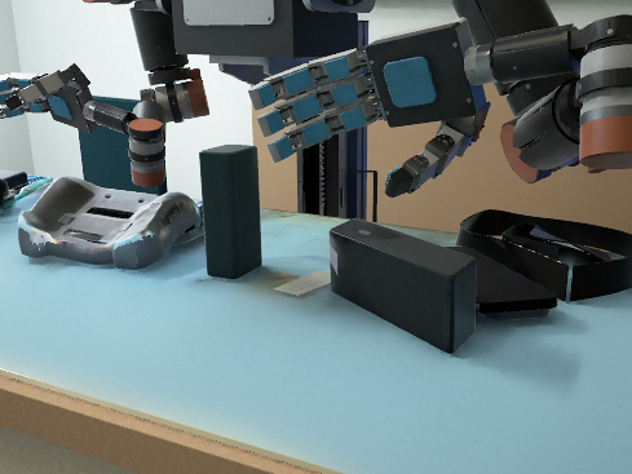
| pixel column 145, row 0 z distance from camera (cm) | 142.3 |
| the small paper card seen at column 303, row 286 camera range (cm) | 60.4 |
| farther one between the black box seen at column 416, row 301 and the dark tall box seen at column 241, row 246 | dark tall box |
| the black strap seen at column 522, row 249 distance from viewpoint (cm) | 61.2 |
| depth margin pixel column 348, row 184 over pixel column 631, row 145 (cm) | 85.7 |
